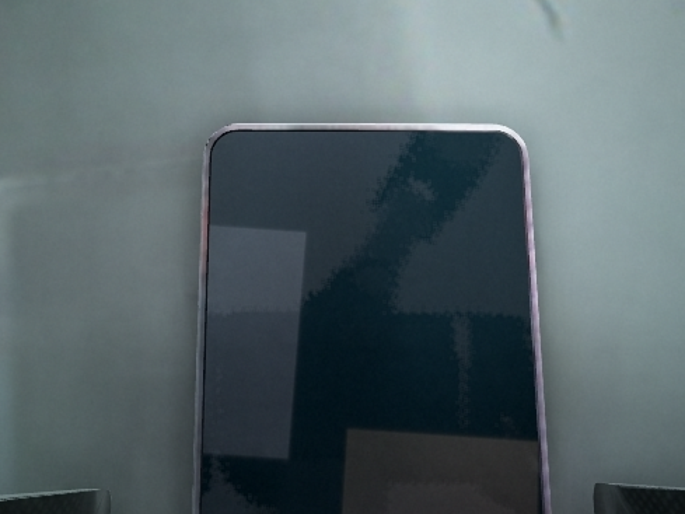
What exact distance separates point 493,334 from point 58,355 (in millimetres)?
101

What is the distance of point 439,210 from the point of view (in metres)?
0.09

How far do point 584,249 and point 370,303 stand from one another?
5.7 centimetres

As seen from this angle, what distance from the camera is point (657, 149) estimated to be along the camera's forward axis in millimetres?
98

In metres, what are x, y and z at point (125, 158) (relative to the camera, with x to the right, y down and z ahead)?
(-0.054, -0.025, 0.096)

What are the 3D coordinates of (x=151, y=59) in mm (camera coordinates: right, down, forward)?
(-49, -51, 98)

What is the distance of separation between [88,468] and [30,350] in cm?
3.1

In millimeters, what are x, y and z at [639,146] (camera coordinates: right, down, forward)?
(76, -29, 98)

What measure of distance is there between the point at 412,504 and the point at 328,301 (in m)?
0.04

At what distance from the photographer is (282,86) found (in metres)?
0.10

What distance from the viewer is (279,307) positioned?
83 millimetres

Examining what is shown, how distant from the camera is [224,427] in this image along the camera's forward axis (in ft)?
0.27

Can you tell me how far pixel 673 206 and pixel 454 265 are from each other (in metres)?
0.06

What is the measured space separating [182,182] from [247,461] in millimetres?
66

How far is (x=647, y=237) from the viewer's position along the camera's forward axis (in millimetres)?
97

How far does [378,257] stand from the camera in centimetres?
8.4

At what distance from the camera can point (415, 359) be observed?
0.272ft

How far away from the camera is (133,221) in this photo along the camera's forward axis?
9.4 cm
